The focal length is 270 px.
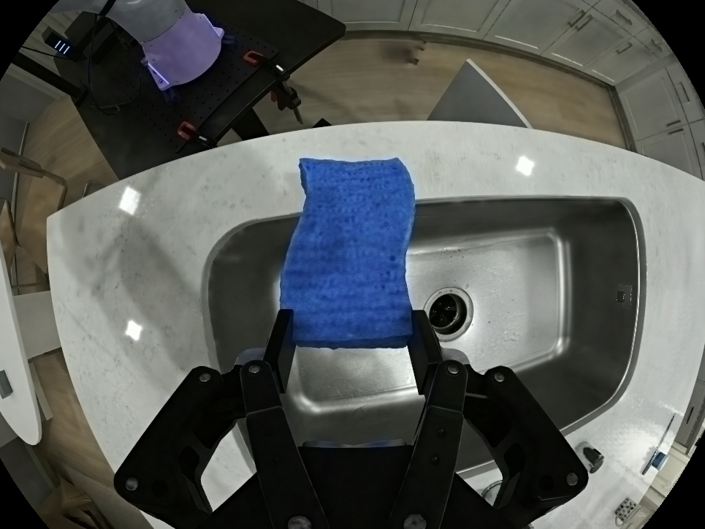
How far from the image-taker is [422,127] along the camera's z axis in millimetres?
276

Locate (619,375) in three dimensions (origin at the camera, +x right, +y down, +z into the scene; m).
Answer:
(0.581, 0.233, 0.345)

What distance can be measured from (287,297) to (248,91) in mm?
505

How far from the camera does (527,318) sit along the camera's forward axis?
54.6 centimetres

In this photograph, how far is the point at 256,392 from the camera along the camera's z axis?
77mm

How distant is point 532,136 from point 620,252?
358 mm

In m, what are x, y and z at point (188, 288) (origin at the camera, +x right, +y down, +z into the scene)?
(-0.188, 0.027, 0.271)

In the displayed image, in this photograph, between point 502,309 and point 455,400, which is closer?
point 455,400

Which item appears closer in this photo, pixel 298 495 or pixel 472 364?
pixel 298 495

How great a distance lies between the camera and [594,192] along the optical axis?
0.291 metres

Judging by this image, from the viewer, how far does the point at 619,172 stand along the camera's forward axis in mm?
294

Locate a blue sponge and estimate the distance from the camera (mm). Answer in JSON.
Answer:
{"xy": [357, 237], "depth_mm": 145}

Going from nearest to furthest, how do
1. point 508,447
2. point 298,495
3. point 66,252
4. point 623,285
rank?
point 298,495
point 508,447
point 66,252
point 623,285

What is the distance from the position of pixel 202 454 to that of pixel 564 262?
74.8 centimetres

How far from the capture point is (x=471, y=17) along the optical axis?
3.047 ft

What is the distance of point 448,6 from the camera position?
87.0 cm

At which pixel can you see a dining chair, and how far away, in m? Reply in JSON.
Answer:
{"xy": [50, 191], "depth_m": 0.673}

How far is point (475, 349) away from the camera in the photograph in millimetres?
544

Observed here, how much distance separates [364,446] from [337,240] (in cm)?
10.3
